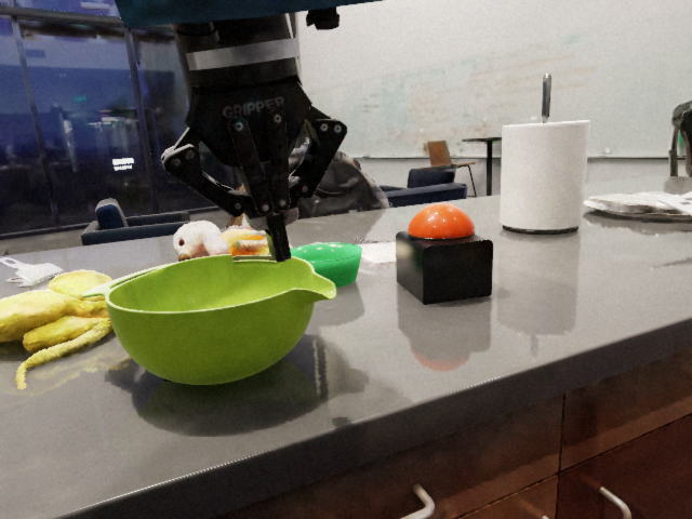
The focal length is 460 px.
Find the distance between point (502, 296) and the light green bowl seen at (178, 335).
Around 416 mm.
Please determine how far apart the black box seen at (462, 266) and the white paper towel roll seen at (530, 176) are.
Around 433 mm.
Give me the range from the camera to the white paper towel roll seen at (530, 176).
Around 918 mm.
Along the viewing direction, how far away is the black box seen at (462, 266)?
Around 586 mm.
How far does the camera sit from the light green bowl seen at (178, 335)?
Around 351 mm.
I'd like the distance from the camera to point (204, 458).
Around 321 mm.
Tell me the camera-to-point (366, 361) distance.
Around 449 mm.
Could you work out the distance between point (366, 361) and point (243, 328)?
Around 140 mm.
